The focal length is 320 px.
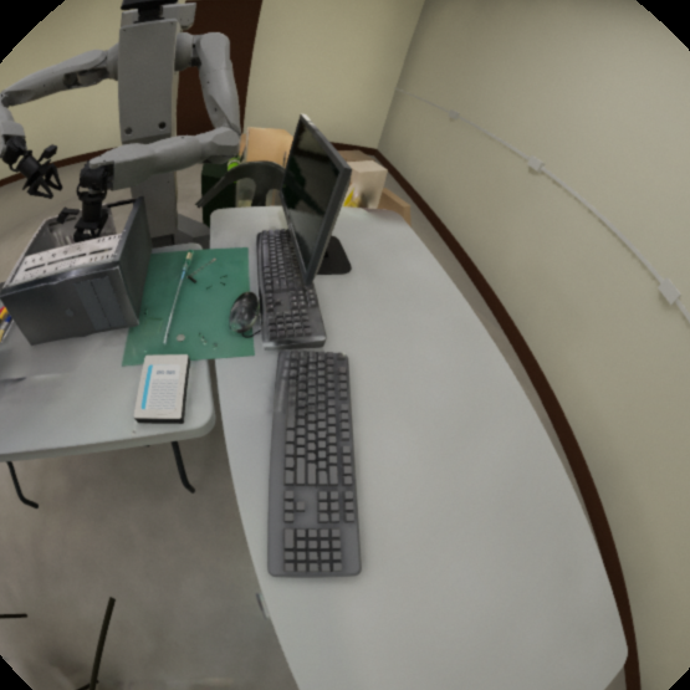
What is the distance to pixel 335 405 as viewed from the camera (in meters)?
0.609

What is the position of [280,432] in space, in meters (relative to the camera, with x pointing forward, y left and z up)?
(0.558, 0.120, -0.159)

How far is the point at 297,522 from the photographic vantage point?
1.507ft

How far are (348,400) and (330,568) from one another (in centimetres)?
32.1

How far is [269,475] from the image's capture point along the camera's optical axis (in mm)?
510

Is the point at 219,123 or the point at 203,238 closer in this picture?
the point at 219,123

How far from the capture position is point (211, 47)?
25.78 inches

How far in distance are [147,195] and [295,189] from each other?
0.681 metres

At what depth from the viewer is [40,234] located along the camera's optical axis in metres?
0.553

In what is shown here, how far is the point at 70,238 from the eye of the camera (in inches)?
25.91

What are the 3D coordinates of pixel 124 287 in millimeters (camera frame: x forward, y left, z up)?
(549, 464, 126)

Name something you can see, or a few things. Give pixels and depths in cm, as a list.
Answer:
- black monitor [313,158]: 66.1 cm
- black keyboard [280,289]: 77.2 cm
- black computer mouse [240,313]: 68.8 cm
- open grey computer case [73,287]: 48.4 cm
- hard drive [163,399]: 52.7 cm
- dark grey chair [274,173]: 126.8 cm

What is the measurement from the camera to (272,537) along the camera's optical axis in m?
0.438

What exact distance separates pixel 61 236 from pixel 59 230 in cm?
2.3

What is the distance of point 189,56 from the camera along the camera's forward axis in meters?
0.650

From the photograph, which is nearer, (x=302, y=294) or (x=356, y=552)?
(x=356, y=552)

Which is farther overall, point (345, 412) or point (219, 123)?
point (219, 123)

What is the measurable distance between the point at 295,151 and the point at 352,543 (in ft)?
3.241
